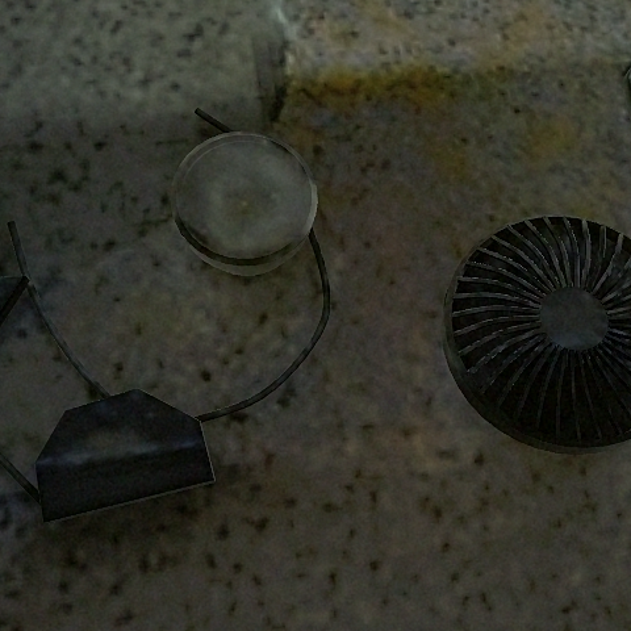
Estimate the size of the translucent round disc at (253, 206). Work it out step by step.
Actual span ≈ 12.0 cm
Edge pixels: (177, 168), (308, 234)
Apparent span = √((308 - 177)² + (234 - 168)²) = 147 px
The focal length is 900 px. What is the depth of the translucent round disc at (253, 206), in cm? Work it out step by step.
Distance from the camera = focal length · actual span / apparent span = 900 · 12.0 / 147 = 73.5 cm
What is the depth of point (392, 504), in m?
0.759
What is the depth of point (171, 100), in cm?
83.7
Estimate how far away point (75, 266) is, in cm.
78.3
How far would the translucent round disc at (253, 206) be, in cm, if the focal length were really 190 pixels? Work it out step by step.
Distance from the camera = focal length · actual span / apparent span = 190 · 12.0 / 147 = 15.5 cm
